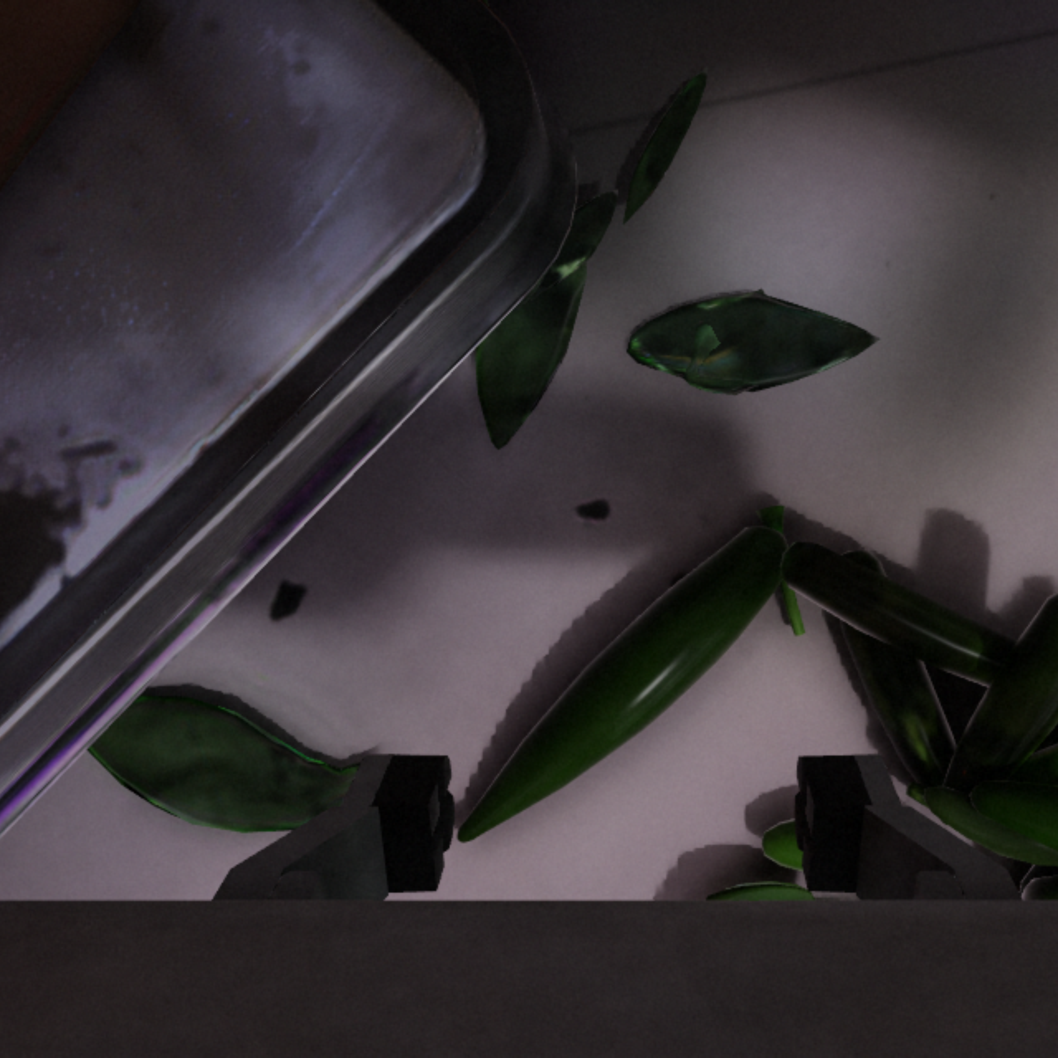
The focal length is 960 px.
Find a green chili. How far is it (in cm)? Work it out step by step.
Location: (683, 647)
Endpoints: (462, 843), (785, 539)
Apparent span = √((785 − 462)² + (843 − 539)²) = 444 px
Real span ≈ 12.3 cm
Distance from the camera = focal length × real span ÷ apparent span = 960 × 12.3 ÷ 444 = 26.6 cm
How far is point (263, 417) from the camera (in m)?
0.194
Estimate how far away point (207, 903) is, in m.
0.124
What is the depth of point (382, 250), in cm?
19.7
